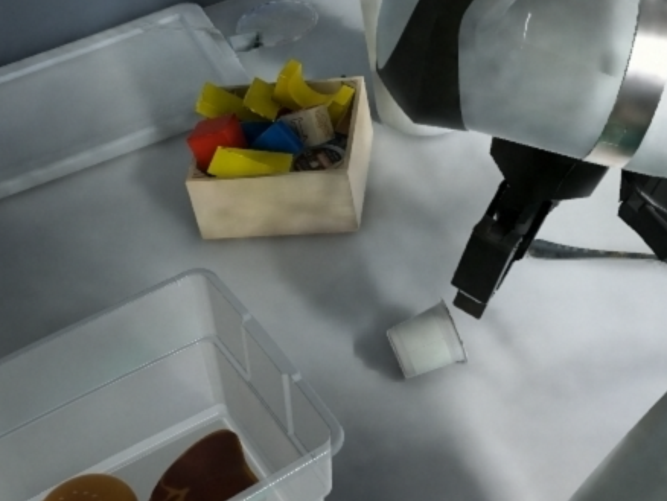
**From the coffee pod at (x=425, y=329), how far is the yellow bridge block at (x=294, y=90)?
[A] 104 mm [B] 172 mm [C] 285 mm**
[C] 285 mm

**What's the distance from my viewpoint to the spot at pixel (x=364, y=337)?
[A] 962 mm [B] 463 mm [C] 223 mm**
[A] 962 mm

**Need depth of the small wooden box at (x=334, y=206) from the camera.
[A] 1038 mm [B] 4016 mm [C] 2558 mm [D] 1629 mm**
[A] 1038 mm

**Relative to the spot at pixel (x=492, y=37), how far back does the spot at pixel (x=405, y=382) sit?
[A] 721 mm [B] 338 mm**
[B] 338 mm

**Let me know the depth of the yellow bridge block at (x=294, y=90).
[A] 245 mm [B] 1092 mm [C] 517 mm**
[B] 1092 mm

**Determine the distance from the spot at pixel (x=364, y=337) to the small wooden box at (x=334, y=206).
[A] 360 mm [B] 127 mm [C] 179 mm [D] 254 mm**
[B] 127 mm

